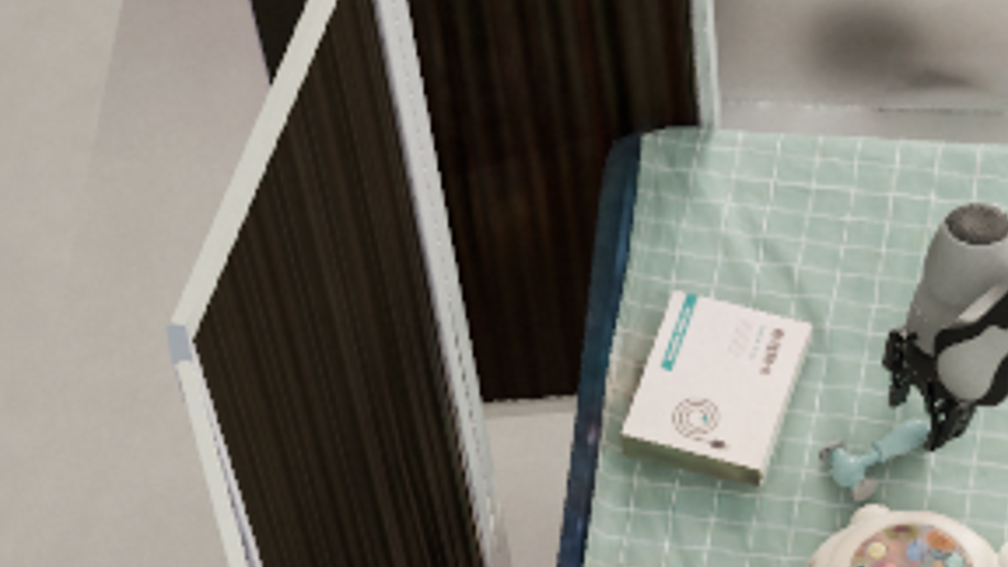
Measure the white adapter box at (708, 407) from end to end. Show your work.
Physical span ≈ 20.8 cm
Endpoints: (687, 472), (743, 308)
Span in the image = √((743 - 687)² + (472 - 308)²) = 173 px
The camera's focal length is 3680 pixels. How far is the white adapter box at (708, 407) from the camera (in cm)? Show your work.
Distance = focal length × physical span / span in the image = 3680 × 20.8 / 173 = 442.5 cm
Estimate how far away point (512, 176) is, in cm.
451.5
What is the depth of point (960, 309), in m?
3.957
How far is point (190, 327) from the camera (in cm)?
315.6
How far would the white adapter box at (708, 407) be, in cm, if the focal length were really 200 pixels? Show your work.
Distance = focal length × physical span / span in the image = 200 × 20.8 / 173 = 24.0 cm
